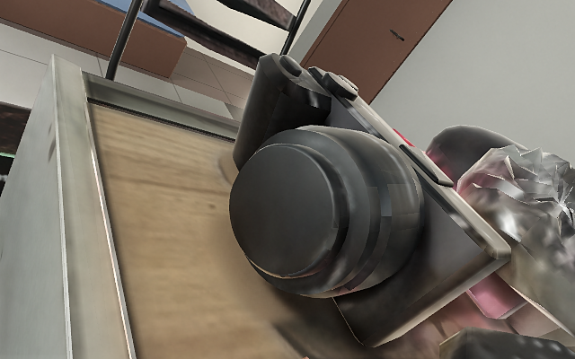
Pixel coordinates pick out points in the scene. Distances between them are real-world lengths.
> What's the distance between the spot at pixel (415,269) and the spot at pixel (564,302)? Write numbers in words.
Five centimetres.
> What's the distance between the spot at pixel (52,312) and the spot at pixel (23,74)? Write numbers in words.
Two hundred three centimetres.
> What's the distance between the spot at pixel (94,243) and the spot at pixel (354,174)? Write numbers in words.
Eight centimetres.
> What's the depth to the spot at pixel (23,74)? Write numbers in words.
One hundred seventy-five centimetres.
> Okay, the spot at pixel (354,174) versus the spot at pixel (564,302): which one's closer to the camera?
The spot at pixel (354,174).
